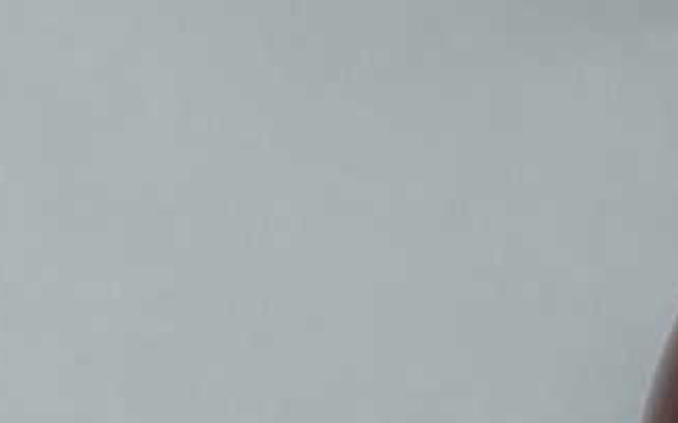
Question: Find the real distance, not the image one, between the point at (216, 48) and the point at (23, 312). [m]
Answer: 0.098 m.

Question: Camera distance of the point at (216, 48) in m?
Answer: 0.401 m.

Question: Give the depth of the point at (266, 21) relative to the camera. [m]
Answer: 0.397 m.

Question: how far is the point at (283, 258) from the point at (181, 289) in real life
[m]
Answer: 0.032 m.

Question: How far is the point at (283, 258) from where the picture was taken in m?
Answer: 0.409 m.

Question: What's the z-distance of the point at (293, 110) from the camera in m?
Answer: 0.400 m.

